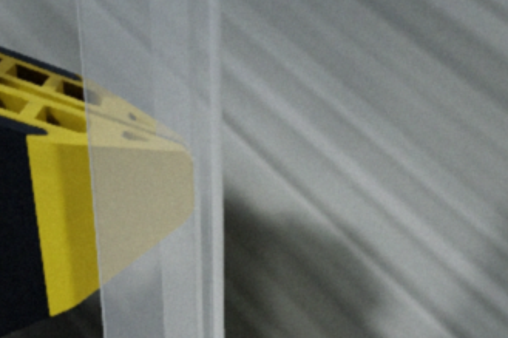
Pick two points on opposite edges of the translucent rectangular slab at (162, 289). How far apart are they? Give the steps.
Actual size ≈ 1.1 cm
Endpoints: (100, 290), (223, 289)
Size in pixels = √((223 − 100)² + (290 − 289)²) = 123 px
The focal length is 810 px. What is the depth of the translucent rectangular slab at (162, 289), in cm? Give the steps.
Distance from the camera = focal length × actual size ÷ size in pixels = 810 × 1.1 ÷ 123 = 7.2 cm
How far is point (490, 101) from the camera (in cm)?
34.3
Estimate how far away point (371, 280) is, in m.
0.323
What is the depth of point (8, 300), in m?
0.156
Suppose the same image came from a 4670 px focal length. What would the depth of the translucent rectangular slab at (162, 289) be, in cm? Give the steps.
Distance from the camera = focal length × actual size ÷ size in pixels = 4670 × 1.1 ÷ 123 = 41.8 cm
